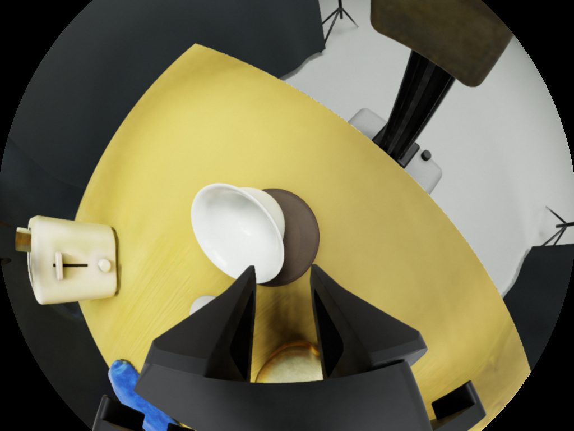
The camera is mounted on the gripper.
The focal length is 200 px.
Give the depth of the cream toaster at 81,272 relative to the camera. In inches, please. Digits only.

6.9

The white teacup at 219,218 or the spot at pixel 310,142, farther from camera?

spot at pixel 310,142

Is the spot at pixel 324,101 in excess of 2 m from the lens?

No

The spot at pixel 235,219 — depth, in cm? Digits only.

18.9

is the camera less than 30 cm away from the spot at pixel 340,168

Yes

